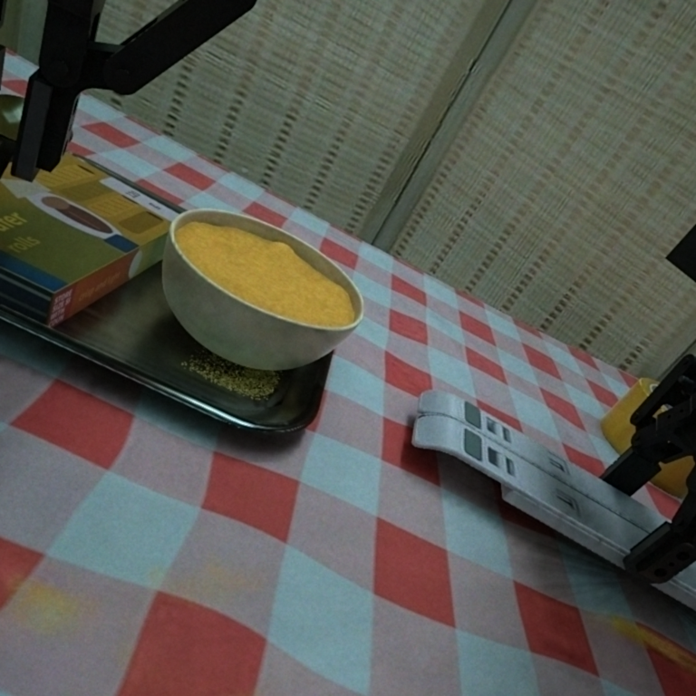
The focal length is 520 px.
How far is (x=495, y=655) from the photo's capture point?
0.748ft

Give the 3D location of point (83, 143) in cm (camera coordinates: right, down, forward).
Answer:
(-22.8, -17.6, 44.8)

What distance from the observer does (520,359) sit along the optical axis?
548mm

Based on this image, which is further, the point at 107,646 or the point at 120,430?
the point at 120,430

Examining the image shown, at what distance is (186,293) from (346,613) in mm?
166

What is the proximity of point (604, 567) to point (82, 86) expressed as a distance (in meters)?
0.365

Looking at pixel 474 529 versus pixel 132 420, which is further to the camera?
pixel 474 529

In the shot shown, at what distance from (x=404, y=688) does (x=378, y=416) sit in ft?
0.528

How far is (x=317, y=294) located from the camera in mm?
317

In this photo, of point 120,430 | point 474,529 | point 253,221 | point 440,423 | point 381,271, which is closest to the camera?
point 120,430

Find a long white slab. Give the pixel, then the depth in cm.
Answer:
[533, 488], 29.9 cm

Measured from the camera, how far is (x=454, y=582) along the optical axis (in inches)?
9.88

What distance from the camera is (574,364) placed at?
623mm

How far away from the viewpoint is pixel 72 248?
10.76 inches

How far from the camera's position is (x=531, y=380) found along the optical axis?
0.515 meters

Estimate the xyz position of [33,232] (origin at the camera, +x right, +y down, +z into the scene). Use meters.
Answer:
(-0.162, -0.060, 0.268)

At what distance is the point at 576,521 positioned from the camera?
0.967ft

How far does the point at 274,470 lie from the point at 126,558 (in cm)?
8.1
